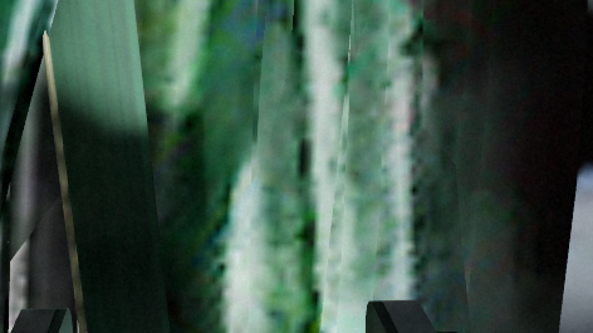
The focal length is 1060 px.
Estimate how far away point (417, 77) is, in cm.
24.8
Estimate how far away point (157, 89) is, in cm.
24.6
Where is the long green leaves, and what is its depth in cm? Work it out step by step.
Position in the image: (93, 10)
Edges: (56, 159), (149, 148)
Size in pixels = sqrt((149 - 56)^2 + (159 - 148)^2) = 94 px
Physical size ≈ 2.1 cm
Distance from the camera = focal length * physical size / size in pixels = 1060 * 2.1 / 94 = 23.7 cm
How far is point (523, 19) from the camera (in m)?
0.246
